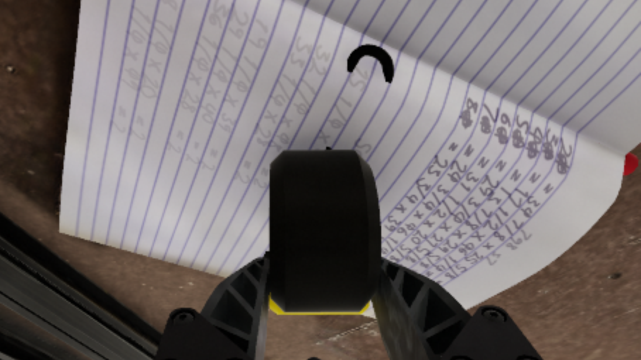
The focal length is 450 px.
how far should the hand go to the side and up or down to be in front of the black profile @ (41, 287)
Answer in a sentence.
Relative to where the gripper currently aims, the black profile @ (41, 287) lies 14.2 centimeters to the left and 5.5 centimeters down.

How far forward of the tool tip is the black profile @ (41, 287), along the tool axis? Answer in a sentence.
The approach depth from the fingertips to the black profile @ (41, 287) is about 4.5 centimeters.

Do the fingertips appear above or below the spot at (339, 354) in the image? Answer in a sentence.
The fingertips appear above the spot at (339, 354) in the image.

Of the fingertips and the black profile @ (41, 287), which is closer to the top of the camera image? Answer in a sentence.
The fingertips are closer to the top edge than the black profile @ (41, 287).

